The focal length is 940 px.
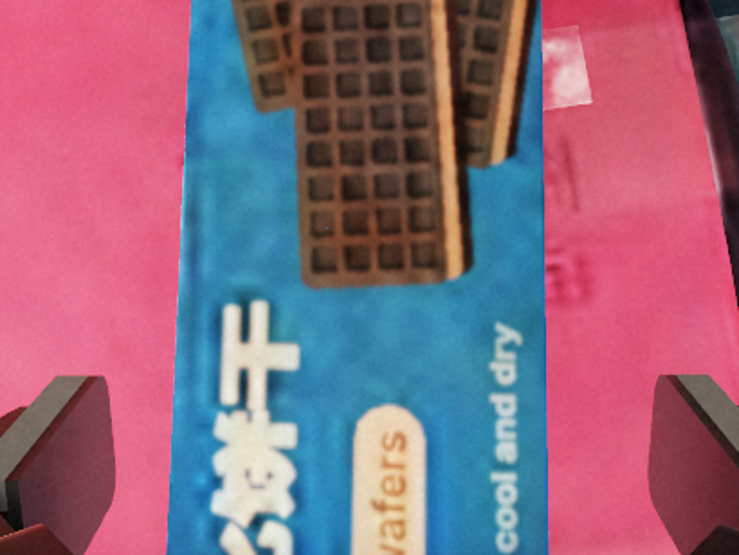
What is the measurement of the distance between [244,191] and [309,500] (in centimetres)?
4.6

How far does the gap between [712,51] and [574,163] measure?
0.172 ft

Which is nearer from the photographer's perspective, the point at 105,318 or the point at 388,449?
the point at 388,449

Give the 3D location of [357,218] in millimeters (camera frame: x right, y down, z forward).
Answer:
(-2, -9, 138)

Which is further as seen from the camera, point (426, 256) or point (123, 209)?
point (123, 209)

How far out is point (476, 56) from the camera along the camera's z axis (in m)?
0.141

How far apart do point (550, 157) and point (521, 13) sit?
12.8 cm

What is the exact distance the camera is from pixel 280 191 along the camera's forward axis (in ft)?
0.453

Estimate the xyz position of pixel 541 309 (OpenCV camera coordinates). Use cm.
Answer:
(2.5, 0.5, 13.6)

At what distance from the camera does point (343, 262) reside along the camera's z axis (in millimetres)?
137

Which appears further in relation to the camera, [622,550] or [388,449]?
[622,550]

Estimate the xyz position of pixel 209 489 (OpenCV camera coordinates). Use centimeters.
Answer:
(-2.3, 3.0, 13.2)

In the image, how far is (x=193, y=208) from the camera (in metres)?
0.138

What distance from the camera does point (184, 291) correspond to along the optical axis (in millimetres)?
136

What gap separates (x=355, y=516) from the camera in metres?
0.131

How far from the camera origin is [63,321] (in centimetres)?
26.0

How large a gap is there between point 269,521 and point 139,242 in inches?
5.86

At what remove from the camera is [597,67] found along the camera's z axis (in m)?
0.271

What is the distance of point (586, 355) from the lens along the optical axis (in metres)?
0.258

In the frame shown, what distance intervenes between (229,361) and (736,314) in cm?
17.5

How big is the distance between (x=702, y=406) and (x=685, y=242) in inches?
5.65
